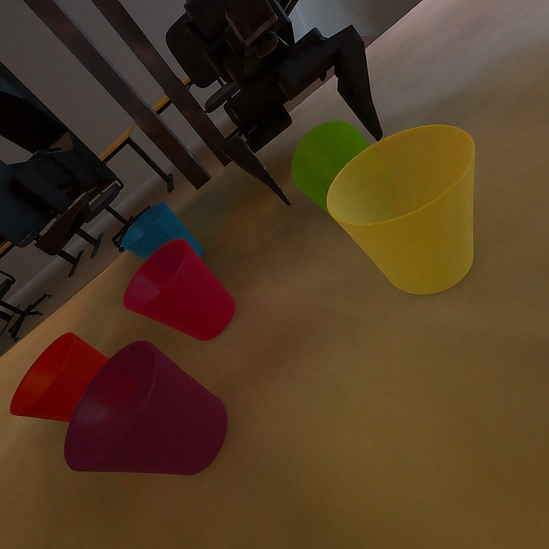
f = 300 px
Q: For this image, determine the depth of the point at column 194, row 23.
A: Around 28 cm
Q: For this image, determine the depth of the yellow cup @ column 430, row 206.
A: Around 14 cm
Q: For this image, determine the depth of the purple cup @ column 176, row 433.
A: Around 19 cm
